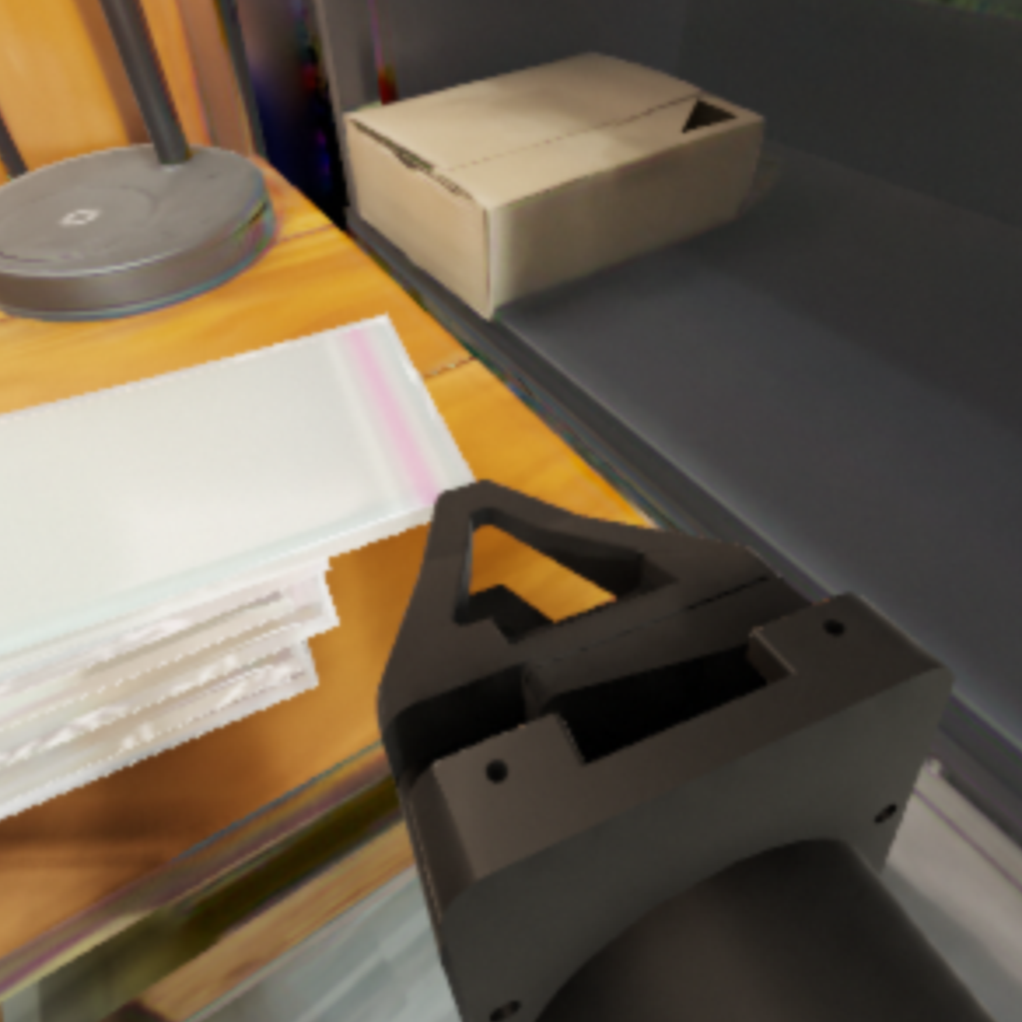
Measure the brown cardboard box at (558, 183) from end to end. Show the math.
Physical size ≈ 23.5 cm
Endpoints: (378, 230), (762, 132)
Size in the image = √((762 − 378)² + (230 − 132)²) = 396 px
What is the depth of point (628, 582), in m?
0.126
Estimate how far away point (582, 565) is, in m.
0.135
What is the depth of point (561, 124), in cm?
37.8
